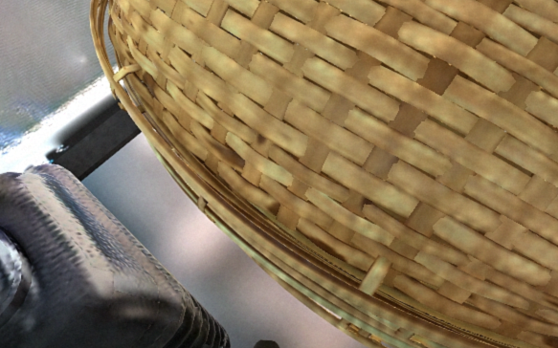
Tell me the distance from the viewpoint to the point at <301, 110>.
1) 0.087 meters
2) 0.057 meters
1
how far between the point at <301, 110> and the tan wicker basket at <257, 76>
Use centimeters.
1.2 centimeters
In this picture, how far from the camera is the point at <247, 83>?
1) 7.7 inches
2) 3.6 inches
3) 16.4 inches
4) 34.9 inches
2
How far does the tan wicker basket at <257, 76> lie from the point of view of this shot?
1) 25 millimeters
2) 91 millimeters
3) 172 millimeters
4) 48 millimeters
2
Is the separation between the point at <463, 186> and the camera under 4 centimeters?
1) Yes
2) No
2
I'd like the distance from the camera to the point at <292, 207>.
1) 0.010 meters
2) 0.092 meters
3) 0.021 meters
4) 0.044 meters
2
